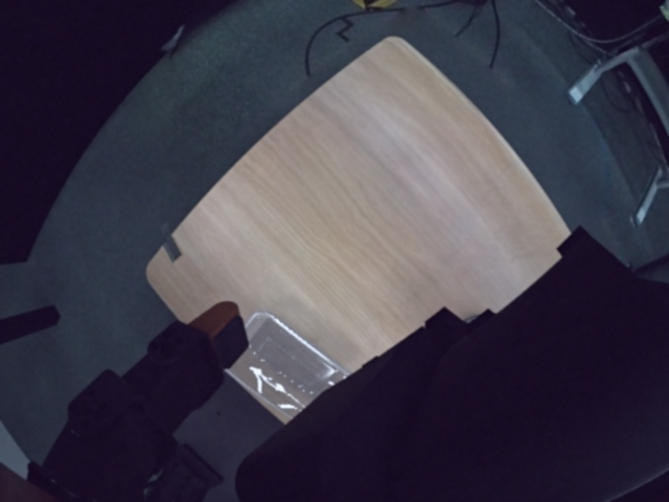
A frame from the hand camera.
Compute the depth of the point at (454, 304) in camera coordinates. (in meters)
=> 0.436 m.
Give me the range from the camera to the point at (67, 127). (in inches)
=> 31.9 in.
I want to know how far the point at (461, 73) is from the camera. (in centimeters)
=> 99.5 cm.
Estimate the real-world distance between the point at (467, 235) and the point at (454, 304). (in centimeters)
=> 10.8 cm.
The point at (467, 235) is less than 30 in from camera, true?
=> Yes.
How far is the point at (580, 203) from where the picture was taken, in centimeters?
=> 101.5 cm.
